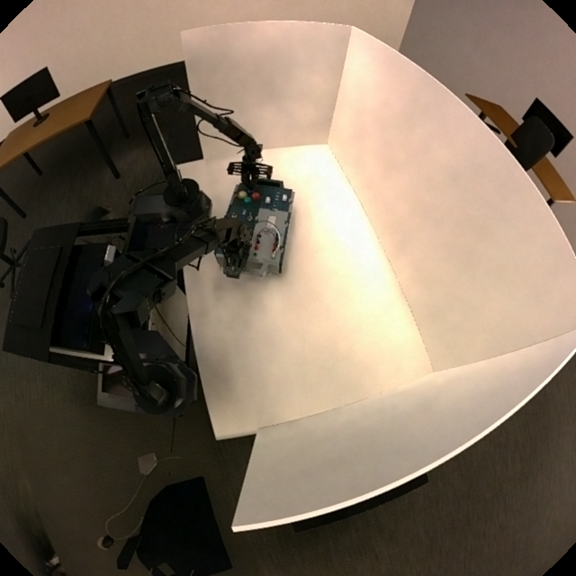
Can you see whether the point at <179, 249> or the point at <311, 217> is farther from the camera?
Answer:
The point at <311, 217>, by depth.
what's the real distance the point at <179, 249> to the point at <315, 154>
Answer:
Estimated: 951 mm.
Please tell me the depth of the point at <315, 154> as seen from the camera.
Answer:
About 1123 mm from the camera.
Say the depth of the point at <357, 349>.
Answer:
807 mm.
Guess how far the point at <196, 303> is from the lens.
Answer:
The point at <196, 303> sits about 827 mm away.
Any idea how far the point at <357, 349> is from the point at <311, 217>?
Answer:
That's roughly 513 mm.
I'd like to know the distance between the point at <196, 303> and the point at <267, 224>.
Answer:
Close to 350 mm.
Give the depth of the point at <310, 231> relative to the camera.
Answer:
About 955 mm from the camera.
